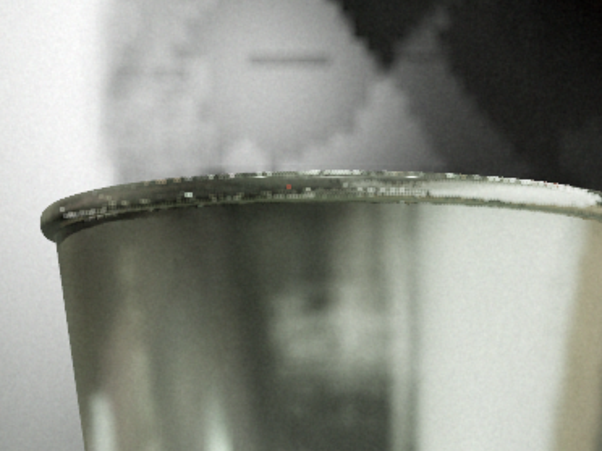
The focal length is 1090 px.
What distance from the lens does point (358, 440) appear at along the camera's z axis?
9.6cm

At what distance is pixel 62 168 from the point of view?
168 millimetres

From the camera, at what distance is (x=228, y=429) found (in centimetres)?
9.8

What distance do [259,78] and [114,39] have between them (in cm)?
2.4

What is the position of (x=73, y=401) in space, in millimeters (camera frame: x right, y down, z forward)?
(-33, 25, 157)

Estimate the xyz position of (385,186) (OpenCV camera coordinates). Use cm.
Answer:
(0.7, -0.3, 9.4)

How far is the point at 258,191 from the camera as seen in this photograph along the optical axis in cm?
9.5

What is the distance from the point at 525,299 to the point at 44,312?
8.5 cm

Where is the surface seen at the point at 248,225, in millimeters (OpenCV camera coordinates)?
(-5, 0, 97)

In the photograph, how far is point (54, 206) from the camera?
0.367 feet

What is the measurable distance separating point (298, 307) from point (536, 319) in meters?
0.02

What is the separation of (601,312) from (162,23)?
0.308 feet

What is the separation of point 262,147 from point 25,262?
1.56 inches

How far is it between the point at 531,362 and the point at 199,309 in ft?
0.10

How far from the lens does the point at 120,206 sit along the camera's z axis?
102mm

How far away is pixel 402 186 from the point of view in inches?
3.71

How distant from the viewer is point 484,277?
0.321 ft

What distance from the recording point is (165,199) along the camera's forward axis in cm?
9.9
